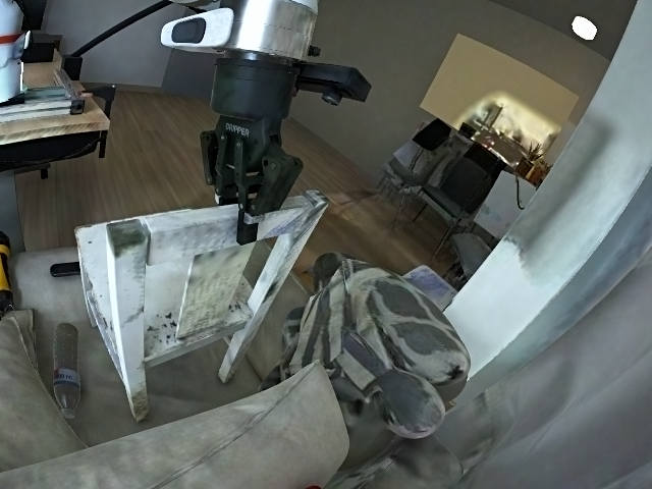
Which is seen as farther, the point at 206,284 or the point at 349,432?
the point at 349,432

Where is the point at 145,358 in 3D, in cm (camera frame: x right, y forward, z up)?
(-24.7, 36.6, -15.5)

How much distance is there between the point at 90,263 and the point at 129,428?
1.158 feet

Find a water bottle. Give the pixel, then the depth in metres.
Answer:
(63,355), 0.467 metres

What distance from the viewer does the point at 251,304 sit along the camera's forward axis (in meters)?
0.513

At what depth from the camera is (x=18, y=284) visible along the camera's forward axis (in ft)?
1.631

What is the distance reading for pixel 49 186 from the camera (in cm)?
130.9

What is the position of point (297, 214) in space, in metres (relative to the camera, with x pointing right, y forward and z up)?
(-0.033, 0.371, 0.035)

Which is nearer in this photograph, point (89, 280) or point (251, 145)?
point (251, 145)

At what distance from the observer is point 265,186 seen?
257 millimetres

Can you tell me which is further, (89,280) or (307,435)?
(89,280)

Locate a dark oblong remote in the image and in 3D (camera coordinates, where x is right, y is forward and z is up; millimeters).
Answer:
(68, 269), at (-628, 595, -61)

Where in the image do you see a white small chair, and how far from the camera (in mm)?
(170,312), 440 mm

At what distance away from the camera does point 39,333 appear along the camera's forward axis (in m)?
0.504

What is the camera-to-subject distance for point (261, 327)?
73.3 cm

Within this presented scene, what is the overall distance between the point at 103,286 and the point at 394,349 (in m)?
0.466

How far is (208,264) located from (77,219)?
147.5 cm

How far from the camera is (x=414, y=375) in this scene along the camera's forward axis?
1.368 ft

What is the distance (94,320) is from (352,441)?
2.057ft

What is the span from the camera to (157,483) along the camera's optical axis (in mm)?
195
